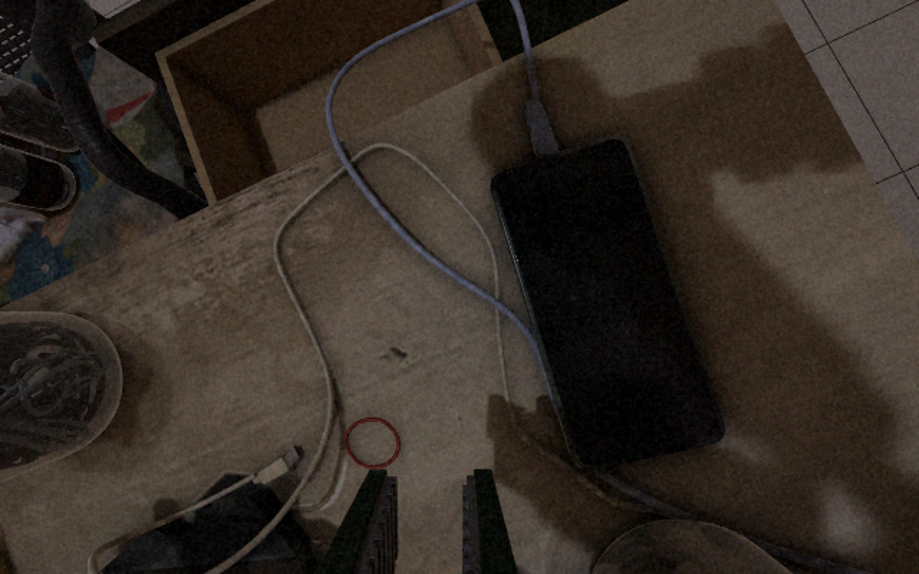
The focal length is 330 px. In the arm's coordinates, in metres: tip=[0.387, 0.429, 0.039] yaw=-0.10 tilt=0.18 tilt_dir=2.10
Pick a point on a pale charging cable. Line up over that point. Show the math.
Pale charging cable: at (412, 29)
Where the gripper would land: (464, 400)
Offset right in the image ≈ -0.042 m
Offset up in the image ≈ 0.254 m
Image right, in the arm's axes = (cos(yaw), sin(yaw)) = (cos(-0.10), sin(-0.10)) = (0.995, -0.100)
Image up, in the arm's axes = (-sin(yaw), cos(yaw)) = (0.100, 0.995)
Move = offset right × image right + offset up × image up = -0.042 × (0.995, -0.100) + 0.254 × (0.100, 0.995) = (-0.016, 0.257) m
Goal = tip + move = (0.387, 0.429) + (-0.016, 0.257) = (0.371, 0.686) m
Length of the move = √((-0.016)² + 0.257²) = 0.257 m
Lined up before the move (within 0.02 m)? 0.257 ≥ 0.02, so no
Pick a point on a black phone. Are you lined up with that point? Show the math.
Black phone: at (629, 366)
Where the gripper would land: (464, 400)
Offset right in the image ≈ 0.087 m
Offset up in the image ≈ 0.023 m
Image right, in the arm's axes = (cos(yaw), sin(yaw)) = (cos(-0.10), sin(-0.10)) = (0.995, -0.100)
Image up, in the arm's axes = (-sin(yaw), cos(yaw)) = (0.100, 0.995)
Move = offset right × image right + offset up × image up = 0.087 × (0.995, -0.100) + 0.023 × (0.100, 0.995) = (0.089, 0.014) m
Goal = tip + move = (0.387, 0.429) + (0.089, 0.014) = (0.476, 0.443) m
Length of the move = √(0.089² + 0.014²) = 0.090 m
Lined up (within 0.02 m)? 0.090 ≥ 0.02, so no
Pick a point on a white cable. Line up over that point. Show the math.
White cable: at (297, 306)
Where the gripper would land: (464, 400)
Offset right in the image ≈ -0.100 m
Offset up in the image ≈ 0.053 m
Image right, in the arm's axes = (cos(yaw), sin(yaw)) = (cos(-0.10), sin(-0.10)) = (0.995, -0.100)
Image up, in the arm's axes = (-sin(yaw), cos(yaw)) = (0.100, 0.995)
Move = offset right × image right + offset up × image up = -0.100 × (0.995, -0.100) + 0.053 × (0.100, 0.995) = (-0.094, 0.063) m
Goal = tip + move = (0.387, 0.429) + (-0.094, 0.063) = (0.293, 0.492) m
Length of the move = √((-0.094)² + 0.063²) = 0.113 m
Lined up before the move (within 0.02 m)? 0.113 ≥ 0.02, so no
